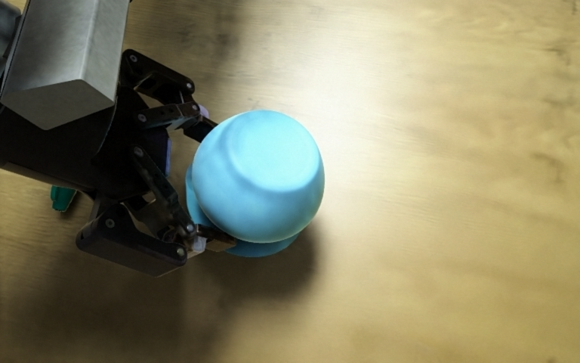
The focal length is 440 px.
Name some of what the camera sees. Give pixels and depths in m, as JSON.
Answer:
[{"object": "blue container", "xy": [260, 158], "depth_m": 0.288}]

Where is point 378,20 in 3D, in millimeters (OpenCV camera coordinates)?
(95, -173, 468)

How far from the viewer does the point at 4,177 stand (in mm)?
439

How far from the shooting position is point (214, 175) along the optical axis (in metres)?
0.287

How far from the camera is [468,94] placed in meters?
0.436

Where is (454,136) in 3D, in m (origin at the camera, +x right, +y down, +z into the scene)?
(0.160, -0.044, 0.424)

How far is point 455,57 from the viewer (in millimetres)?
449

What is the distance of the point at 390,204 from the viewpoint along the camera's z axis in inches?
16.07

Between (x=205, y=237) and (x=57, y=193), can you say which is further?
(x=57, y=193)

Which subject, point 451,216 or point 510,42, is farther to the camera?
point 510,42

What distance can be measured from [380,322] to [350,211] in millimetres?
101

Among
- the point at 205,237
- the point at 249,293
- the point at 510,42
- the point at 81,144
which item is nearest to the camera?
the point at 81,144

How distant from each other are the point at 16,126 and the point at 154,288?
0.741 ft

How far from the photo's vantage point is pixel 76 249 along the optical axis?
41.3 cm

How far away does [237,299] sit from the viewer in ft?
1.282

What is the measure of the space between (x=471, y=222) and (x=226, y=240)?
0.756 ft

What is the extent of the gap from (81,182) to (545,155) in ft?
1.305

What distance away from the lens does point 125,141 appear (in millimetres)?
270
